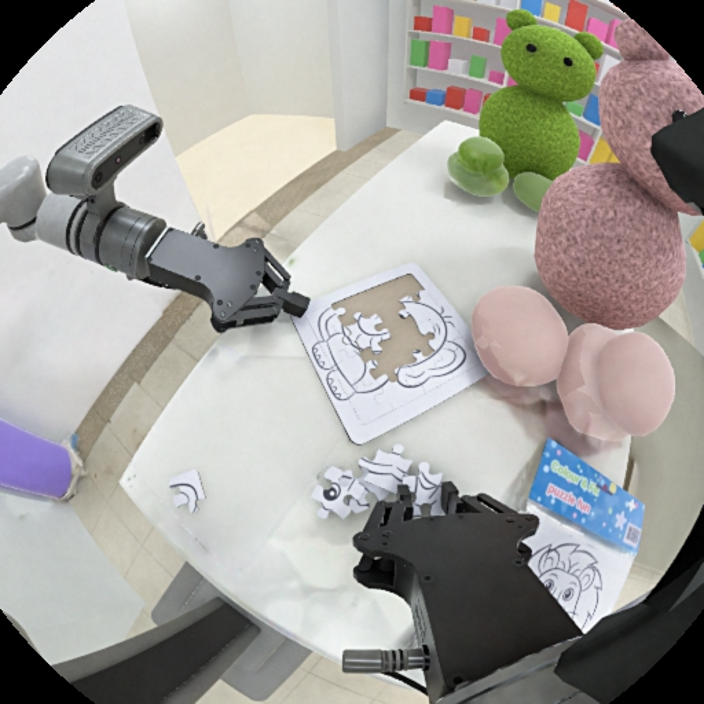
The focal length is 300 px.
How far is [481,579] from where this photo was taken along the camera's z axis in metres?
0.076

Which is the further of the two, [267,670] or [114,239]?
[267,670]

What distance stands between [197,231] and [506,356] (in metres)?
0.277

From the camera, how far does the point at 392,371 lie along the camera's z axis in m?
0.237

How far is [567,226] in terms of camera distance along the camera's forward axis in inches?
6.93

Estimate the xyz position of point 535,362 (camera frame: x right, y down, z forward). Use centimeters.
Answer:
(13.5, 0.8, 19.3)

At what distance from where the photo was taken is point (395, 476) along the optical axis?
0.197 metres

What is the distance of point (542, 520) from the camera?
0.162m

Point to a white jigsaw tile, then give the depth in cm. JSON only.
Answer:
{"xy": [425, 490], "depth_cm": 18.2}

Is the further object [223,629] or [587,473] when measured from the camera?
[223,629]

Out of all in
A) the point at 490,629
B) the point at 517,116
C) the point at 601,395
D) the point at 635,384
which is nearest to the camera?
the point at 490,629

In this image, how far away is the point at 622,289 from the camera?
16.4 cm

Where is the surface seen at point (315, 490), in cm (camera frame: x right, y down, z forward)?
(-2.6, 9.7, 19.4)

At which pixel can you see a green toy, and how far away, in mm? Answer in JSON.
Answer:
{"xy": [510, 147], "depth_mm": 311}

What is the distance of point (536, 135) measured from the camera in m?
0.273

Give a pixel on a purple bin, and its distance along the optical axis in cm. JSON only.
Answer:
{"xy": [40, 476], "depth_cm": 73.8}

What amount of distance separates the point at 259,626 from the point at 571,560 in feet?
2.824

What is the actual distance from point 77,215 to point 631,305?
0.465 metres

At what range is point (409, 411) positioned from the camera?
0.219 m

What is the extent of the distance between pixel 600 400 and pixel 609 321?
86 millimetres

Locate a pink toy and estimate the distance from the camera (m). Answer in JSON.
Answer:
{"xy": [587, 246], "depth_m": 0.167}
